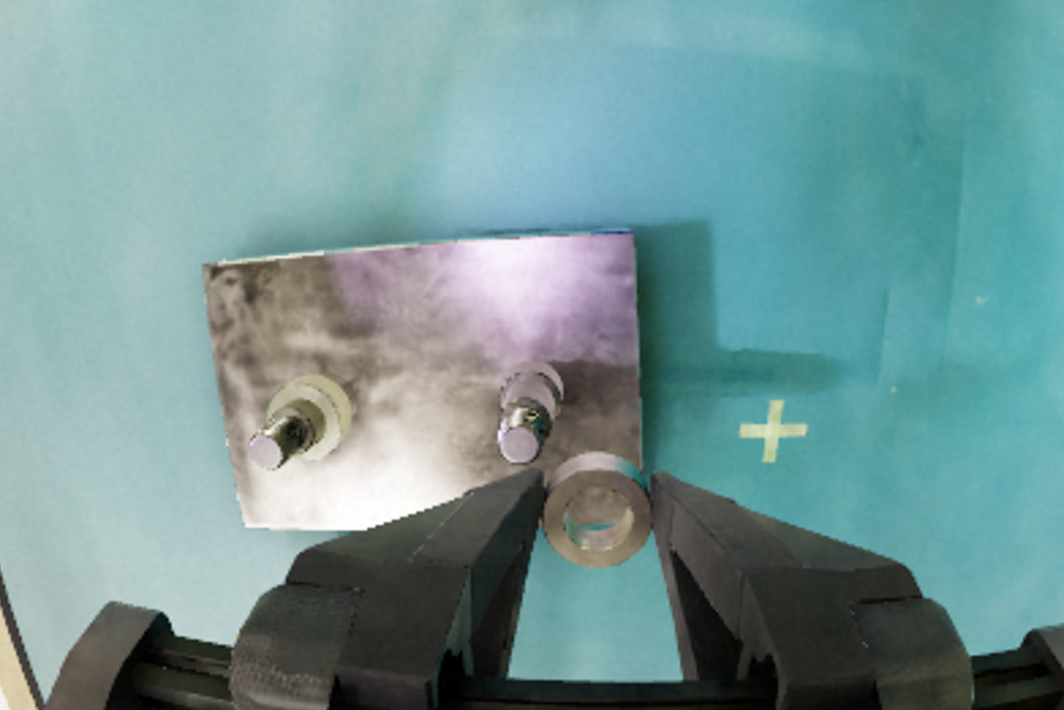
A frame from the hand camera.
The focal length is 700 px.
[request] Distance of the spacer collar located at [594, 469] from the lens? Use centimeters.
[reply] 15.0
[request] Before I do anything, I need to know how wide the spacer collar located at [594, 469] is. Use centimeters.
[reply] 2.5
